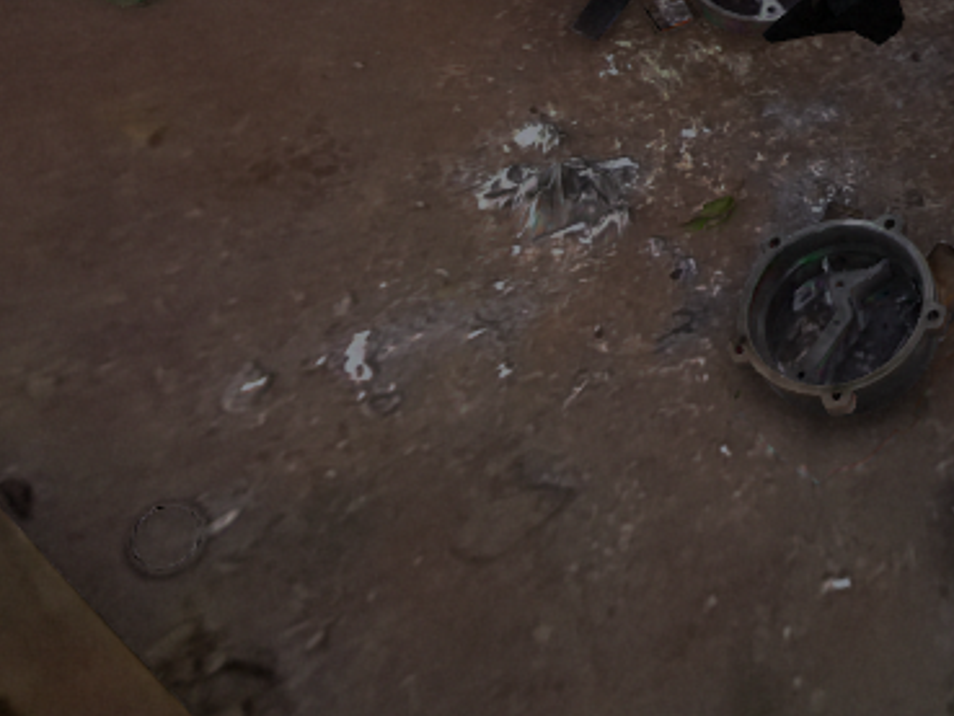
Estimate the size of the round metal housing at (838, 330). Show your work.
Real span ~ 18.4 cm
Endpoints: (799, 408), (899, 214)
Span in the image = sqrt((899 - 799)**2 + (408 - 214)**2) = 218 px
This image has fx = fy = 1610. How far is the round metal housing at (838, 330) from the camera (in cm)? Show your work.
Depth = focal length * real span / span in the image = 1610 * 18.4 / 218 = 135.9 cm
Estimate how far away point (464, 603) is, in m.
1.29
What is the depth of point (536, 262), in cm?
145.0
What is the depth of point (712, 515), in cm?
131.4
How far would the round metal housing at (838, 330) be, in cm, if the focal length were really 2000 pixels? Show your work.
Depth = focal length * real span / span in the image = 2000 * 18.4 / 218 = 168.8 cm
